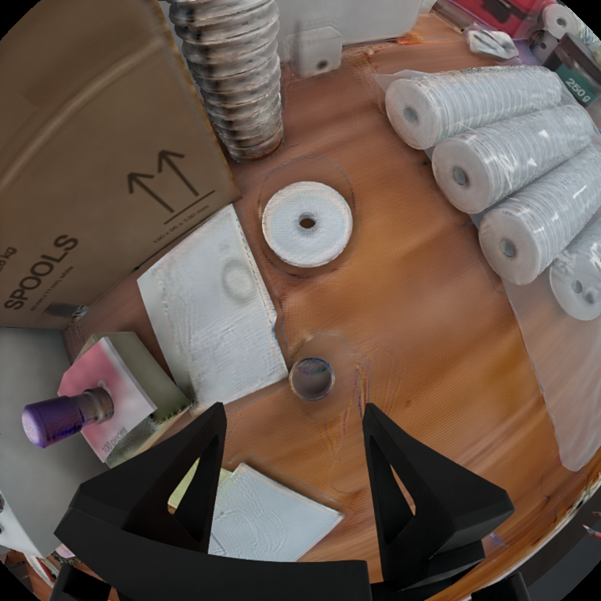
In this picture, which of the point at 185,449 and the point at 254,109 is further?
the point at 254,109

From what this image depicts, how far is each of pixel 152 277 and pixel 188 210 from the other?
2.23 inches

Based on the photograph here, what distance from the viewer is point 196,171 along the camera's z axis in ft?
0.42

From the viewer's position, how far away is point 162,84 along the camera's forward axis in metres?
0.07

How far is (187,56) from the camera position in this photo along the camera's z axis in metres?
0.08

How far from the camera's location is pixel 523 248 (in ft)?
0.42

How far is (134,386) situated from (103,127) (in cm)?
12.5

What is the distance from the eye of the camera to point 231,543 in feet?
0.50

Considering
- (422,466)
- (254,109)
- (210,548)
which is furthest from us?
(210,548)

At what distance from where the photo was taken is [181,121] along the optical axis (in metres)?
0.09

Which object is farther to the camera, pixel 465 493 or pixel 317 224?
pixel 317 224

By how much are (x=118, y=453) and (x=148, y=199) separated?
0.15 metres

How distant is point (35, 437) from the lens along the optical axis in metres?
0.07

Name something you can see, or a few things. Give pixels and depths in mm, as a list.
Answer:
- single white spool (321, 203): 166 mm
- white roll (449, 149): 140 mm
- grey ribbed cylinder (220, 31): 66 mm
- white rectangular sheet (203, 347): 170 mm
- small round cap (305, 386): 165 mm

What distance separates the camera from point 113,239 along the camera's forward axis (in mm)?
132

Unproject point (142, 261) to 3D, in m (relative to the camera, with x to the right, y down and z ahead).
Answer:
(-0.114, -0.028, 0.173)

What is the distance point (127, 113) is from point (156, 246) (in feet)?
0.36

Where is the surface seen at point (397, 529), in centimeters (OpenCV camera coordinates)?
(3.7, 8.7, 7.4)
